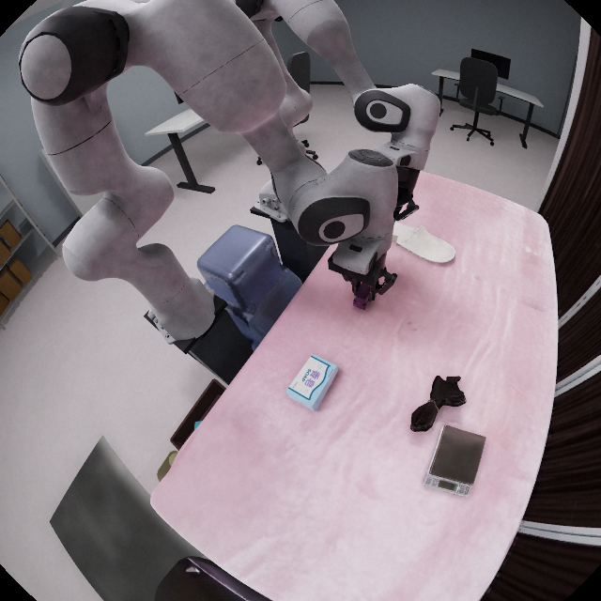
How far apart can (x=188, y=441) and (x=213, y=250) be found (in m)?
0.548

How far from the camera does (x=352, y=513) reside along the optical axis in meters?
0.390

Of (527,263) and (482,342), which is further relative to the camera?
(527,263)

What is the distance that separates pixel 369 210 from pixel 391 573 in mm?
633

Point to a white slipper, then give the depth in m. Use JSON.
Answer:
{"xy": [439, 251], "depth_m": 0.686}

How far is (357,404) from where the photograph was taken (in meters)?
0.514

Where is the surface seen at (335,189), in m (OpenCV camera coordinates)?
(0.048, -0.153, 0.356)

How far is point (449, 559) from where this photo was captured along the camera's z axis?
0.964ft

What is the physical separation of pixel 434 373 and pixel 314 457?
0.986 ft

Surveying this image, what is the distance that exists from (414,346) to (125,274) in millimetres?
603

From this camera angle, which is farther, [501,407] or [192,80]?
[501,407]

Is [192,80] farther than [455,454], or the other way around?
[455,454]

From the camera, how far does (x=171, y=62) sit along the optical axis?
16.4cm

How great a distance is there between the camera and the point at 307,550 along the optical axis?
35.5cm

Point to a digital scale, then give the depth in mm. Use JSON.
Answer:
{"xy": [451, 448], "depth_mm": 414}

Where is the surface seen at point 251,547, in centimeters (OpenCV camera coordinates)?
(-9.3, 46.5, 36.7)

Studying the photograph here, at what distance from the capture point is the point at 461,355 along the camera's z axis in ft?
1.744

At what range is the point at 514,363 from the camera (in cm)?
49.1

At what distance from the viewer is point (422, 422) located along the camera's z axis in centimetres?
42.9
